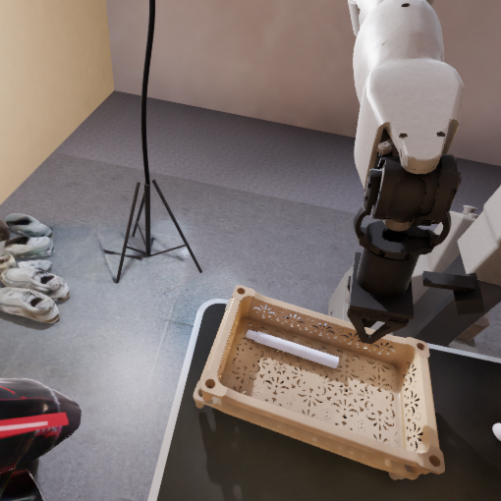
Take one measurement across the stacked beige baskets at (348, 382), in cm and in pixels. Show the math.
Actual size ≈ 31.5 cm
Edge pixels: (218, 337), (435, 413)
Size in the image = sqrt((435 - 218)^2 + (413 - 337)^2) = 230 px
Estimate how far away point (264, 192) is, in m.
2.243
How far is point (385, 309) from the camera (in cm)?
38.5
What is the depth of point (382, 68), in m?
0.386
